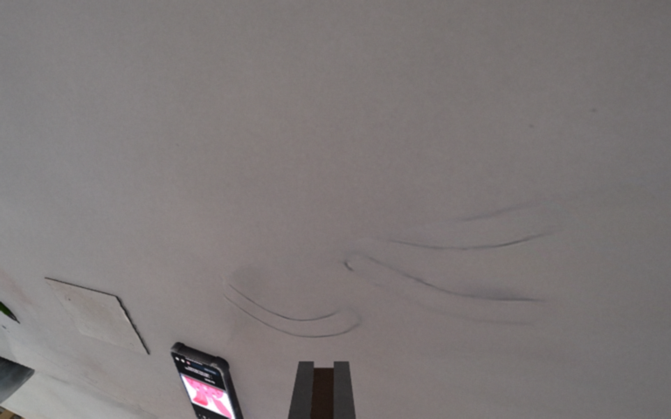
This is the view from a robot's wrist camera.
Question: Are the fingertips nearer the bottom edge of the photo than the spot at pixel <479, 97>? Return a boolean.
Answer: true

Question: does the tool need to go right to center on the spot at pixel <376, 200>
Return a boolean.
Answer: true

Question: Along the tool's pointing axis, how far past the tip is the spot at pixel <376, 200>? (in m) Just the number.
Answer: 0.211

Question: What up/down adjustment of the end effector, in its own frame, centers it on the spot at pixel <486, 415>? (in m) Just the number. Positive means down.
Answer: 0.234

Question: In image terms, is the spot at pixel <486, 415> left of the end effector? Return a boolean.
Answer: false

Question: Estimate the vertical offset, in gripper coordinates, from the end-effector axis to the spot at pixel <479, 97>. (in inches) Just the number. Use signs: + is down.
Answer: -2.1

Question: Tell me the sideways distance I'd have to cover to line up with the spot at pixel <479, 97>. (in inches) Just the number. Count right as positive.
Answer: 3.2

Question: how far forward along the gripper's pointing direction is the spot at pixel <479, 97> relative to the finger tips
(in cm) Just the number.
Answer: 16.4

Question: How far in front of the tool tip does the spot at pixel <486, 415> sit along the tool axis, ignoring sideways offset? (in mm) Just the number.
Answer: 233

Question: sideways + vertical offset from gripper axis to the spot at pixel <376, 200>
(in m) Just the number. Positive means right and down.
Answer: [0.031, 0.021]

